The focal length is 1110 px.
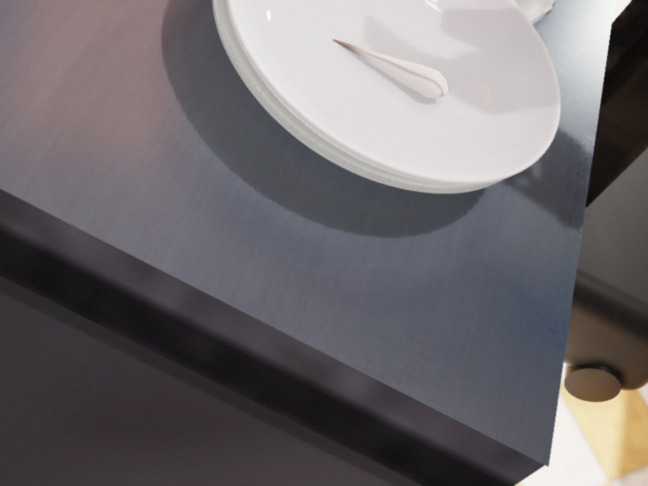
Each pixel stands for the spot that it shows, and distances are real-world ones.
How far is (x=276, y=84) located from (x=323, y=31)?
116 millimetres

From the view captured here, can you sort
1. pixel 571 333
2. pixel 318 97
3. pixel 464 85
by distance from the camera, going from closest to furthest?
pixel 318 97
pixel 464 85
pixel 571 333

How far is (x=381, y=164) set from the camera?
2.756 feet

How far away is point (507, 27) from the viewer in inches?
40.67

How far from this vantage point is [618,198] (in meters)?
2.01

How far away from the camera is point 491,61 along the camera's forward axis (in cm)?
102.2

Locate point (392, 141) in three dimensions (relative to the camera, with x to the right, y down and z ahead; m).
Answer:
(0.057, -0.084, 0.919)

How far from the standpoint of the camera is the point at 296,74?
919mm

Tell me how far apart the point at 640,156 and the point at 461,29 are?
118.0 cm

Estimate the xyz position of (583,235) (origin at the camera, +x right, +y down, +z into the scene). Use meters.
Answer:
(0.449, -0.012, 1.913)

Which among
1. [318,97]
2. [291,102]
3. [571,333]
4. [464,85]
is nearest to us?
[291,102]

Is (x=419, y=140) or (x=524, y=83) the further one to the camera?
(x=524, y=83)

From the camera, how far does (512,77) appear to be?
1.01 meters

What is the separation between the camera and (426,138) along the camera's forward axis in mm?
940

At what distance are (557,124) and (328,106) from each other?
20.2cm

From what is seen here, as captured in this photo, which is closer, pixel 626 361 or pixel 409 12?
pixel 409 12

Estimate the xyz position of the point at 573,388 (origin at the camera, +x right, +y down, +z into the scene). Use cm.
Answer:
(45.2, 26.4, 200.8)

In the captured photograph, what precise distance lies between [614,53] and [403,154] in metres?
0.93

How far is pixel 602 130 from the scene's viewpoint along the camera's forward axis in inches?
69.67

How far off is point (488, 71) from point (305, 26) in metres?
0.18

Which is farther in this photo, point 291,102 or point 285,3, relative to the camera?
point 285,3

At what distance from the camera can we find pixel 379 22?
1.01 m

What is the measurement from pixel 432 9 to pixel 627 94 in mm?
763
